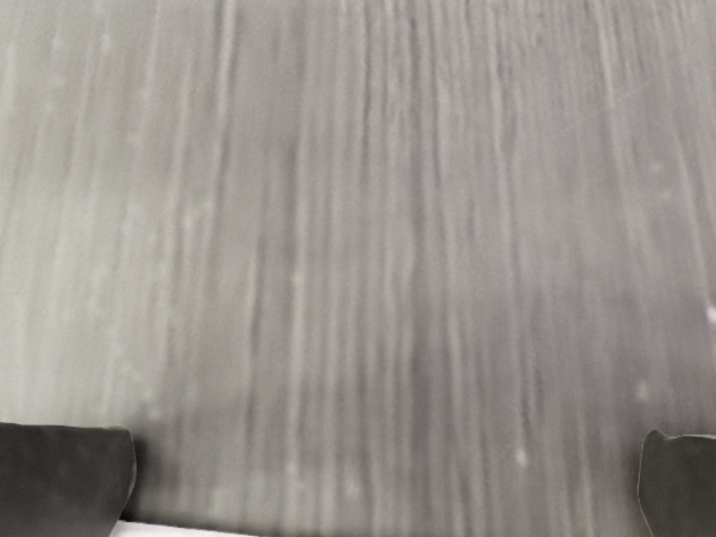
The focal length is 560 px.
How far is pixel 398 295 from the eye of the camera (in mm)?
107

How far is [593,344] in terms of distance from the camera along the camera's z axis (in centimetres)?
10.3

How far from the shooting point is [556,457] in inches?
3.90

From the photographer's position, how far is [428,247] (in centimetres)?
10.9

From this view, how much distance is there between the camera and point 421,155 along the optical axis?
4.45 inches

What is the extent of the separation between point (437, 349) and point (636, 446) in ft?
0.127

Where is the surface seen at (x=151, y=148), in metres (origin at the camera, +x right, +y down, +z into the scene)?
(-0.042, -0.025, 0.118)

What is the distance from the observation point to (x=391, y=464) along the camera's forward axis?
10.1 cm

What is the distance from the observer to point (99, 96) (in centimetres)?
12.1

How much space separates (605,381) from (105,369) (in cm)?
9.1

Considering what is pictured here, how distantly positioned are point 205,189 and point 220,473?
0.175 ft

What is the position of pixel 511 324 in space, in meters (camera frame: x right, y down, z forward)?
(0.029, 0.010, 0.104)

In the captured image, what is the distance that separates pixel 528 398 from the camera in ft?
0.333

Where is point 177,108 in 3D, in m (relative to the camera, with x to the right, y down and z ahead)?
(-0.038, -0.034, 0.119)

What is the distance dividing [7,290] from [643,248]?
4.83 inches

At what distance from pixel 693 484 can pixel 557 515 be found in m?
0.027

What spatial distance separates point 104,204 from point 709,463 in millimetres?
112

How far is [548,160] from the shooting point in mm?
111
